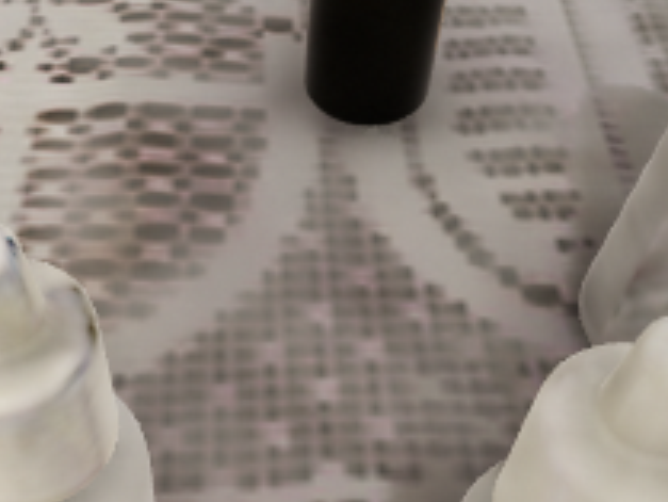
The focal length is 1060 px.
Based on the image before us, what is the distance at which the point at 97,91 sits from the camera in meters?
0.20

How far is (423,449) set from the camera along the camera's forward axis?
15.2 cm

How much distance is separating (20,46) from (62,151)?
0.03m

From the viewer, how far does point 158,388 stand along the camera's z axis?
0.507 feet

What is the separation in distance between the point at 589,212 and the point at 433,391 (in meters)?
0.05

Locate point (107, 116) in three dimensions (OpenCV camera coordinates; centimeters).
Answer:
(-4.2, -2.5, 19.4)

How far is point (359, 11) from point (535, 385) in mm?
66

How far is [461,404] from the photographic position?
0.16 m

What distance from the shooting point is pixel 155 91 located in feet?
0.65

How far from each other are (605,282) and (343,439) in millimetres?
45

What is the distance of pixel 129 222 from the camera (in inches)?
6.95

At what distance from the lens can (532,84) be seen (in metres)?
0.21

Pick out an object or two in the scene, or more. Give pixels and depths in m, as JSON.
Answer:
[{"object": "black dropper bottle", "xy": [372, 68], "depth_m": 0.184}]

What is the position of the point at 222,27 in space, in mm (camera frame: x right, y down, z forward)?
(-23, -45, 214)

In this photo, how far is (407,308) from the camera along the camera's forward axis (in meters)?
0.17
